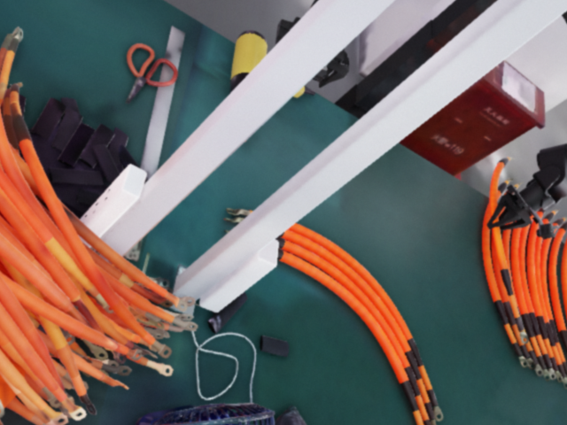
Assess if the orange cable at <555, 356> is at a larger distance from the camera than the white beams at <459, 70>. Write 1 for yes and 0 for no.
1

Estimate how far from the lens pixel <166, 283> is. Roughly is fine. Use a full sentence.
Pixel <166, 283> lies at roughly 110cm from the camera.

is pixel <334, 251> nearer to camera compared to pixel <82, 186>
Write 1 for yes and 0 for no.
0

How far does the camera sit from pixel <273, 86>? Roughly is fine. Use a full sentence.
The distance between the lens and pixel <273, 86> is 72cm.

